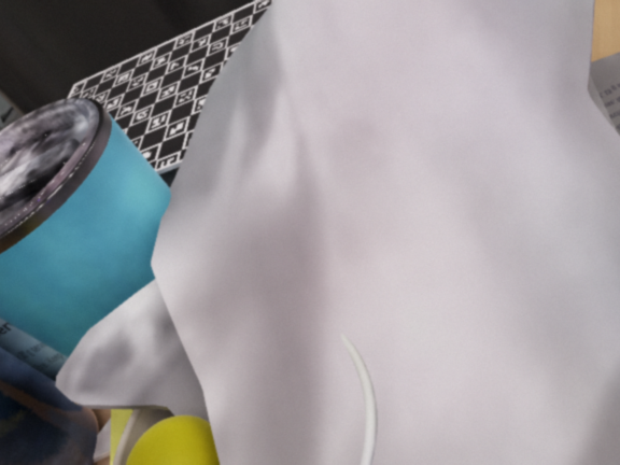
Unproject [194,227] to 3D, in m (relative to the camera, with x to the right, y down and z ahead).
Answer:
(-0.045, -0.002, 0.238)

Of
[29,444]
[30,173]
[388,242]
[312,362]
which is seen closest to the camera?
[312,362]

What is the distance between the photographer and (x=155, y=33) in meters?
0.791

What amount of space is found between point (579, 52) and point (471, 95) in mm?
51

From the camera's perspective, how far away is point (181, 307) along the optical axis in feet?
0.649

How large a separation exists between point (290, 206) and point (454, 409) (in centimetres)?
10.4

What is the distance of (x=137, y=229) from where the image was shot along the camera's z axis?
0.795ft

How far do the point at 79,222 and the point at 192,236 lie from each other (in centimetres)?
4.0

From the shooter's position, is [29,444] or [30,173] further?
[29,444]

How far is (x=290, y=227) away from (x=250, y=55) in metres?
0.142

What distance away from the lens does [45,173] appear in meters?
0.237

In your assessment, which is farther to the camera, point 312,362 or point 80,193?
point 80,193

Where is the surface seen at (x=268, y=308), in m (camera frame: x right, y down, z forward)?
(-0.013, 0.024, 0.192)

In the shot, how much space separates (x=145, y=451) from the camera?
170mm

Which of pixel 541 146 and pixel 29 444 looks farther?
pixel 29 444

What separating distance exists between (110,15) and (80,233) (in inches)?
24.62

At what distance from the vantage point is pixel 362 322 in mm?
186

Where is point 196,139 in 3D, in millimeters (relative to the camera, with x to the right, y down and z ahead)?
(-56, -46, 305)

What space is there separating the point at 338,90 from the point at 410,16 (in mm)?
47

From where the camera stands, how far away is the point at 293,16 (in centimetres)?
30.9

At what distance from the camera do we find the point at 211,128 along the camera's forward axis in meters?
0.305

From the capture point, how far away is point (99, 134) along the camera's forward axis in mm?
231

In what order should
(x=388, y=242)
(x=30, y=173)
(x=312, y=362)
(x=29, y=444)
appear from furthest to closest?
(x=29, y=444) → (x=30, y=173) → (x=388, y=242) → (x=312, y=362)
